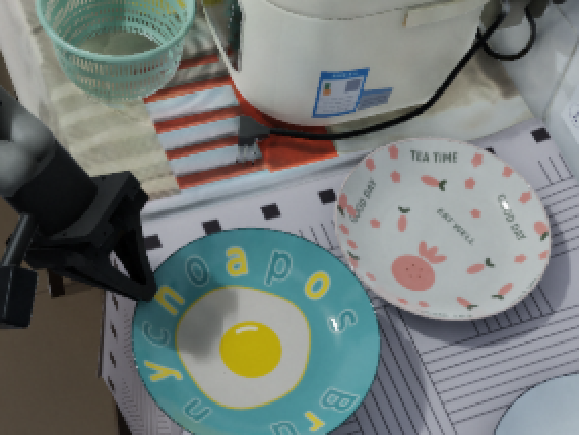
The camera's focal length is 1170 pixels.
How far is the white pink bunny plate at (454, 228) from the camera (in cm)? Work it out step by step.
True size ~ 19.8 cm
Edges: (335, 229), (550, 229)
Apparent size = 550 - 335 = 215 px
Distance from the camera = focal length * true size / apparent size = 1170 * 19.8 / 215 = 107.7 cm
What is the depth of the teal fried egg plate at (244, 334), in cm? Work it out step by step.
True size ~ 19.7 cm
Edges: (132, 340), (381, 340)
Apparent size = 381 - 132 = 249 px
Distance from the camera = focal length * true size / apparent size = 1170 * 19.7 / 249 = 92.6 cm
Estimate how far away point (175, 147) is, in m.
1.099
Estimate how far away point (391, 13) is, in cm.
100.1
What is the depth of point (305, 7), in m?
0.975
